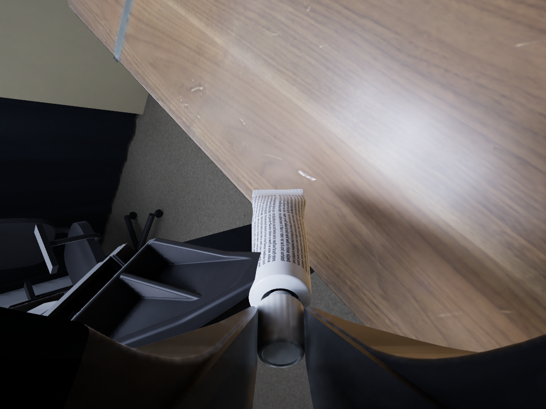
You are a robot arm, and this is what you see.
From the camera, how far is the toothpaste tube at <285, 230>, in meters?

Approx. 0.133 m.

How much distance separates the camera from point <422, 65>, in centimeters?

Approx. 19.6 cm.

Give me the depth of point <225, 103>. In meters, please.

Approx. 0.312 m.

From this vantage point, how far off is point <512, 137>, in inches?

Approx. 6.8 in.

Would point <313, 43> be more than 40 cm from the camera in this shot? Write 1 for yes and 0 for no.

0

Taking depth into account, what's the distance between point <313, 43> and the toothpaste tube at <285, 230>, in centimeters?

Approx. 18.4 cm.

